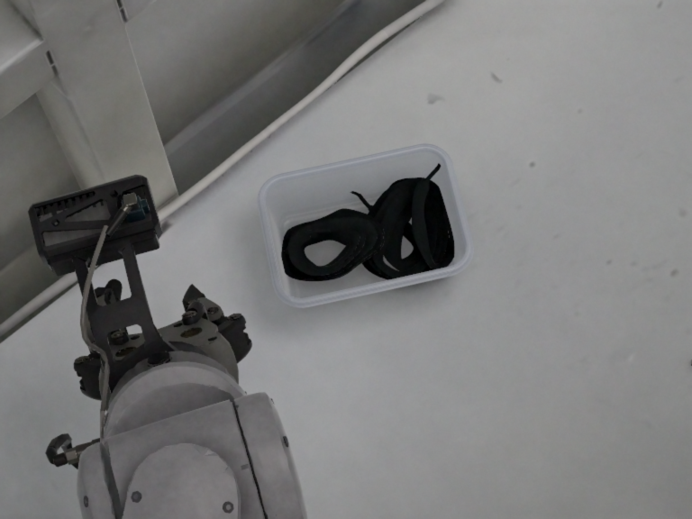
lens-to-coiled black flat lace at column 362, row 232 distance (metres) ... 1.20
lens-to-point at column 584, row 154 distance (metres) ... 1.25
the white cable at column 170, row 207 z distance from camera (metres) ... 1.23
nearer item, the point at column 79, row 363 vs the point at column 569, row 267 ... point at column 79, row 363
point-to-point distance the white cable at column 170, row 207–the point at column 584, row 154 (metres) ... 0.30
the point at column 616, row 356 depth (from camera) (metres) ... 1.20
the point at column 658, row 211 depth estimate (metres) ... 1.23
